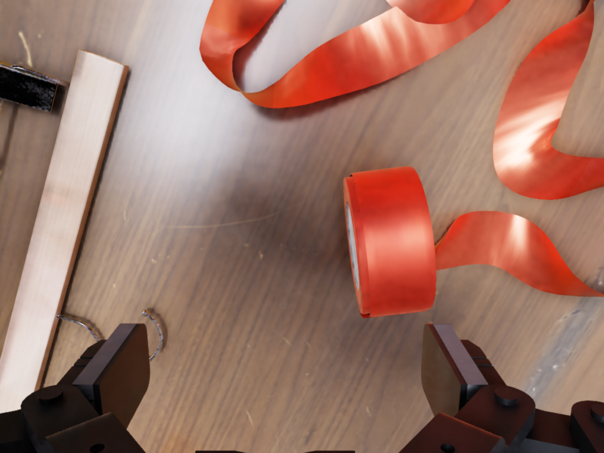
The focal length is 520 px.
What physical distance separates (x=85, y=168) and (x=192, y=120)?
0.243ft

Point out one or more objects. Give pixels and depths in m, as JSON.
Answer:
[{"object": "wooden hanger", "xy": [33, 330], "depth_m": 0.352}, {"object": "red orange ribbon", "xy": [398, 281], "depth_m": 0.270}]

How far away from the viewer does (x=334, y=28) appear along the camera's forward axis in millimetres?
318

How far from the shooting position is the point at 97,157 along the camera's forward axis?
0.324m

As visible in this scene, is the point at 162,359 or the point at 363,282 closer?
the point at 363,282

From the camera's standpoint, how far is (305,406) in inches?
15.08

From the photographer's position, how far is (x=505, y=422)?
0.106 m

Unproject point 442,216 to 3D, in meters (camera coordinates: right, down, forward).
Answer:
(0.095, -0.007, 0.348)

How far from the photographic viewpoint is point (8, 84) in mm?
302

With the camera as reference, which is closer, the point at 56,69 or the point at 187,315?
the point at 56,69

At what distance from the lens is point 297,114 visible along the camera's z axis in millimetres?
331

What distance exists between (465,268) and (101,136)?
256 mm

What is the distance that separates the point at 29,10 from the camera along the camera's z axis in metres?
0.314

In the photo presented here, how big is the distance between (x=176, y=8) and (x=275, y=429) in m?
0.300

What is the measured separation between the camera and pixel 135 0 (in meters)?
0.313

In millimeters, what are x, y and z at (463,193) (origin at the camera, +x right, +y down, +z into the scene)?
(108, -22, 344)

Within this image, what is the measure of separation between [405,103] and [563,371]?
22.8 cm

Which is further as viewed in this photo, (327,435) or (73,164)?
(327,435)
